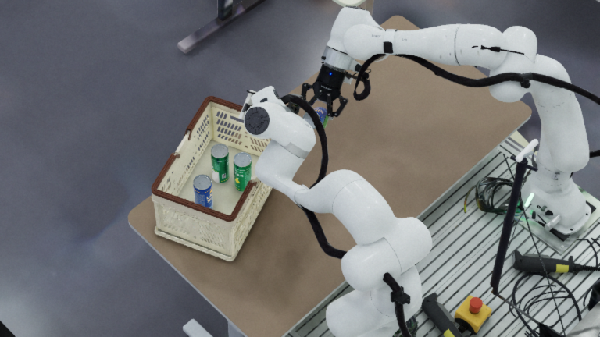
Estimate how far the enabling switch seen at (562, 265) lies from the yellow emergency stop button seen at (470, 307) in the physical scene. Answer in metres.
0.35 m.
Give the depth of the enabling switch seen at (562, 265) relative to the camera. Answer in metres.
3.19 m.
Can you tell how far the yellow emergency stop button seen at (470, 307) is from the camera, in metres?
3.04 m.
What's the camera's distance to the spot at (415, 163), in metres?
3.28 m.
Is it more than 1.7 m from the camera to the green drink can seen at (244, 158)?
Yes.
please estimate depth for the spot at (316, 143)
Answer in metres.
3.32 m.
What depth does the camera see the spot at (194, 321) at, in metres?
3.89 m.
